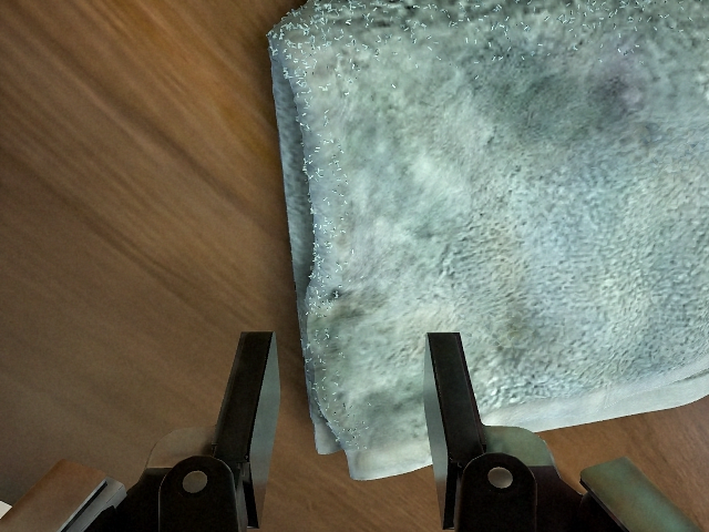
The distance from the camera to the surface at (470,22) is 15 centimeters.
The distance from the camera to the surface at (152,410) comes out to 24 centimeters.
In camera coordinates, the surface at (445,51) has a depth of 16 centimeters.
